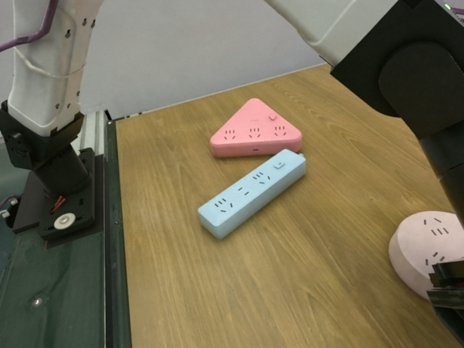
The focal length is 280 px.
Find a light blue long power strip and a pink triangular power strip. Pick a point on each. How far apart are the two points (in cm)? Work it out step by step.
Light blue long power strip: at (215, 217), depth ~ 35.2 cm
Pink triangular power strip: at (258, 130), depth ~ 47.5 cm
Gap in the image plane ~ 14.3 cm
Depth gap = 47.5 - 35.2 = 12.3 cm
Straight-line distance = sqrt(gap in the image plane**2 + depth gap**2) = sqrt(14.3**2 + 12.3**2) = 18.9 cm
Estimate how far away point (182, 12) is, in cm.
62.2
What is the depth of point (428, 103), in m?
0.163
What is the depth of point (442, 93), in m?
0.157
